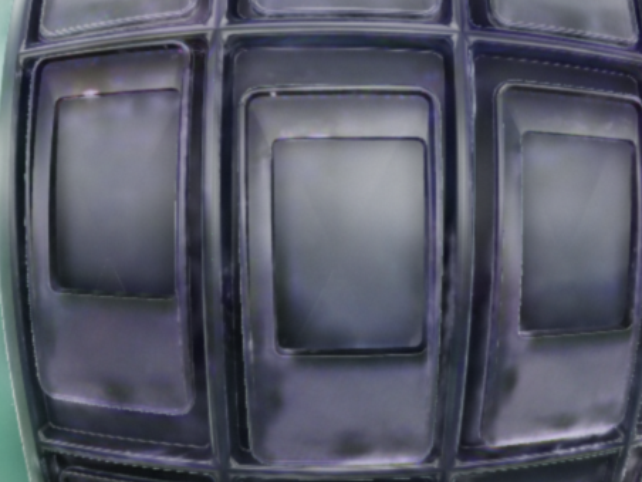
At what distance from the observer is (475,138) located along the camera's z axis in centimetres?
12.8

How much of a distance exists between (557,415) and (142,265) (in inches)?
5.45

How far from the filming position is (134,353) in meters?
0.130

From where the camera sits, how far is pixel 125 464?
0.438 ft

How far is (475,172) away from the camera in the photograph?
0.423ft

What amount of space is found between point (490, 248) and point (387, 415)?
0.190 ft

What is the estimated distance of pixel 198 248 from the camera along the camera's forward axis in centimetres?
13.3

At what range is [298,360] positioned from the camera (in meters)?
0.129

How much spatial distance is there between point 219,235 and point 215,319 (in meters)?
0.024

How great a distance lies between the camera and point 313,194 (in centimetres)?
13.1

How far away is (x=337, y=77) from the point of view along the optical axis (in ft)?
0.420

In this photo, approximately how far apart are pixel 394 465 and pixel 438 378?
31 millimetres

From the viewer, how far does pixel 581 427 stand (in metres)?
0.131

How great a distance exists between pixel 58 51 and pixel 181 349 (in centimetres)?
9.9

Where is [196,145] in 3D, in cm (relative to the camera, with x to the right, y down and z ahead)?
(-3.6, -2.7, 13.0)

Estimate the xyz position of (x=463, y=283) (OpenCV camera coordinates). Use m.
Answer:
(0.040, 0.012, 0.127)

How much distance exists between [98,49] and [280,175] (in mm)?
69

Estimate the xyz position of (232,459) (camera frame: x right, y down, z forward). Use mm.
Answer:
(-27, 68, 133)
